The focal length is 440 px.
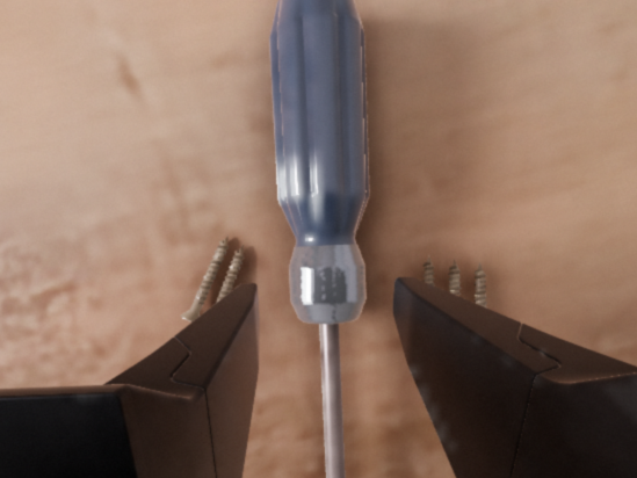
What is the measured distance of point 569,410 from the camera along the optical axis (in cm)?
5.5

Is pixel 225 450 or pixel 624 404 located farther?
pixel 225 450

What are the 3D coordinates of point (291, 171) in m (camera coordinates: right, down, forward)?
(-0.008, -0.019, 0.122)

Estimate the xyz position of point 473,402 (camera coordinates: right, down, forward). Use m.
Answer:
(0.026, 0.027, 0.075)

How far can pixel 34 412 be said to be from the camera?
33 millimetres

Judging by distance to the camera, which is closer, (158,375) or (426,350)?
(158,375)

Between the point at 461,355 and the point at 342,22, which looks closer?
the point at 461,355

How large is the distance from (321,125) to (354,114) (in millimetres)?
10

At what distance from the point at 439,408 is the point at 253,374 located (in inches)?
1.49

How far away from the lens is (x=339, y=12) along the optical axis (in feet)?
0.404

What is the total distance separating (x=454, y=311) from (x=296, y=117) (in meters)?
0.067

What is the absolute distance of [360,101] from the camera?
125 millimetres

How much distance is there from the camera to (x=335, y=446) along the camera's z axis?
12.8 centimetres

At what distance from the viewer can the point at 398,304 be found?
10.7 centimetres

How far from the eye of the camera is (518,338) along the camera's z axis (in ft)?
0.240

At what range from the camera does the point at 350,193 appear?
0.122m

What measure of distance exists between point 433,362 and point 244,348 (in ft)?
0.123

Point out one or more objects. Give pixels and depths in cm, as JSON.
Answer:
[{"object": "metal screw", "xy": [204, 284], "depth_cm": 13.7}, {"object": "blue handled screwdriver", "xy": [338, 179], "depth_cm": 12.0}]
